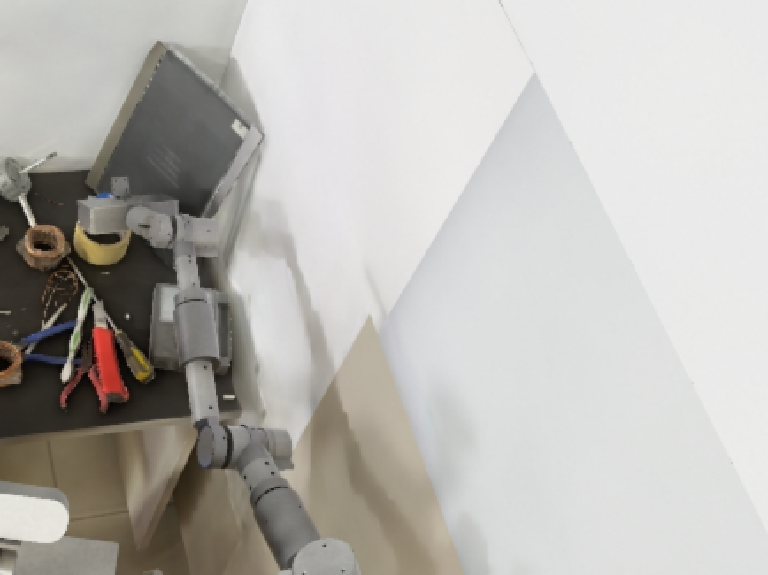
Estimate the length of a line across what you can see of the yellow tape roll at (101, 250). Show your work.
Actual size ≈ 9.6 cm
Opposite edges: (72, 242), (126, 249)
Size in the image = √((126 − 72)² + (249 − 242)²) = 54 px
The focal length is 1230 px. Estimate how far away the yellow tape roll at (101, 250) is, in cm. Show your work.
Depth = focal length × actual size / size in the image = 1230 × 9.6 / 54 = 218.7 cm
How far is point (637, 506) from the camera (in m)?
1.21
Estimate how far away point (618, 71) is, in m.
1.20
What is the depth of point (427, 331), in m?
1.59
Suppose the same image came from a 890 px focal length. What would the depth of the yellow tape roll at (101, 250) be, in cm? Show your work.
Depth = focal length × actual size / size in the image = 890 × 9.6 / 54 = 158.2 cm
